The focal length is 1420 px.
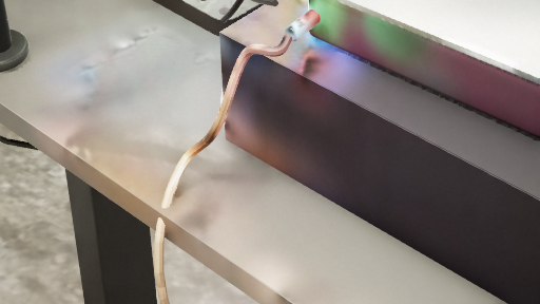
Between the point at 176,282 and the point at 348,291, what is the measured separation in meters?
1.406

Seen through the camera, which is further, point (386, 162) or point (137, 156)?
point (137, 156)

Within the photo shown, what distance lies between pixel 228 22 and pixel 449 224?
30.1cm

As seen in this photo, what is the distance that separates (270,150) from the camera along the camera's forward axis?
0.969 meters

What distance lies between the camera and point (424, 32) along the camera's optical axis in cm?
85.9

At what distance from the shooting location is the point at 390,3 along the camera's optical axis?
88.4cm

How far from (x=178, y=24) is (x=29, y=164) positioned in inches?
56.33

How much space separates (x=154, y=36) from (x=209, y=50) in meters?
0.048

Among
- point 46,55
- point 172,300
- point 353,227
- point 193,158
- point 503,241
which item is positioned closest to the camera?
point 503,241

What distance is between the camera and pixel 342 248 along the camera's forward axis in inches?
35.94

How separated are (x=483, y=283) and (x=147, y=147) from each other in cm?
26.5

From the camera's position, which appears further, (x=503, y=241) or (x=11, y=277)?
(x=11, y=277)

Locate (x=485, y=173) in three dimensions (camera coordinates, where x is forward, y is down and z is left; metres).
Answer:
(0.826, 0.013, -0.126)

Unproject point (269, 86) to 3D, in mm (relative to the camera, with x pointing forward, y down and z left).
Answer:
(934, -43, 0)

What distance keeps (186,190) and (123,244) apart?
75.5cm

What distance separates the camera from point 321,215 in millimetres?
938

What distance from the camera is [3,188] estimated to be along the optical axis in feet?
8.032

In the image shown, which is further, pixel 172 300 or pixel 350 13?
pixel 172 300

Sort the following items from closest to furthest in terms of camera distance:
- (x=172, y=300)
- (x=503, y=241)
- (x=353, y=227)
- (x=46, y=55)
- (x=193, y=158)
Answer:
1. (x=503, y=241)
2. (x=353, y=227)
3. (x=193, y=158)
4. (x=46, y=55)
5. (x=172, y=300)

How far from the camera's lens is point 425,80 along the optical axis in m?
0.880

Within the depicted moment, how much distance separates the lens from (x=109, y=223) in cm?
166.4

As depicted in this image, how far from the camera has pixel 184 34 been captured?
110.7 cm

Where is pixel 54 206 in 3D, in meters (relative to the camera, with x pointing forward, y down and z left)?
(2.412, 0.092, 0.367)
